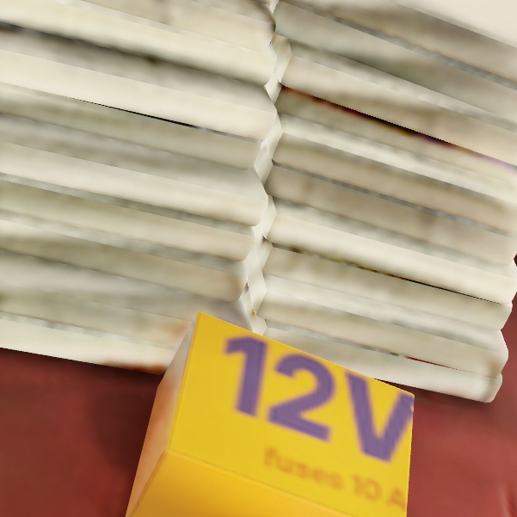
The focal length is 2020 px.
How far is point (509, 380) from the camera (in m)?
0.60
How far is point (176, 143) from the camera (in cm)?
50.9
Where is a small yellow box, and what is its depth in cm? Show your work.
Pixel: (261, 504)
Edges: (150, 417), (406, 507)
Apparent size = sqrt((406 - 150)^2 + (507 - 417)^2) = 271 px
True size ≈ 6.6 cm
Distance from the camera = focal length * true size / apparent size = 2020 * 6.6 / 271 = 49.2 cm
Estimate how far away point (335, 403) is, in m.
0.50
